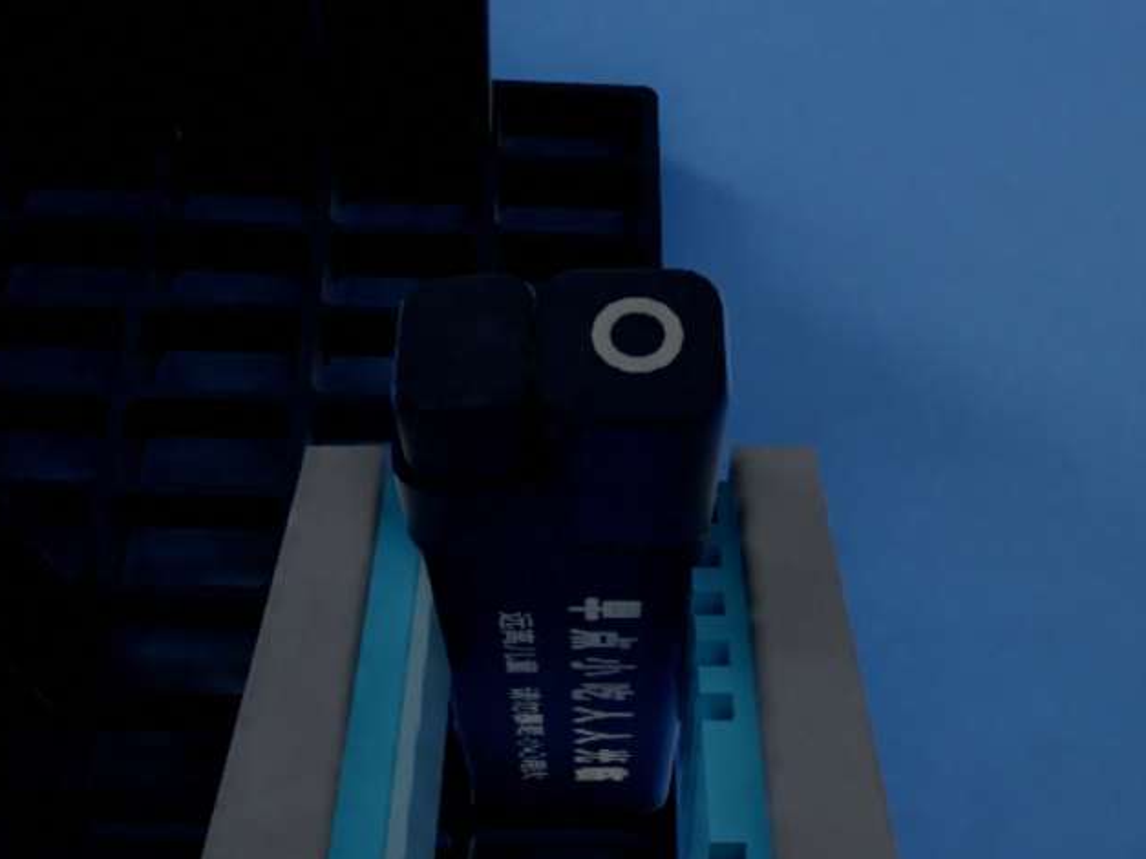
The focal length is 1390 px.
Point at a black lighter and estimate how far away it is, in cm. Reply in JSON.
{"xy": [580, 530], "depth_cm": 8.7}
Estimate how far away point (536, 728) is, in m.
0.120
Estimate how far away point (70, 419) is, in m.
0.168
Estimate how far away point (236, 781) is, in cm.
7.7
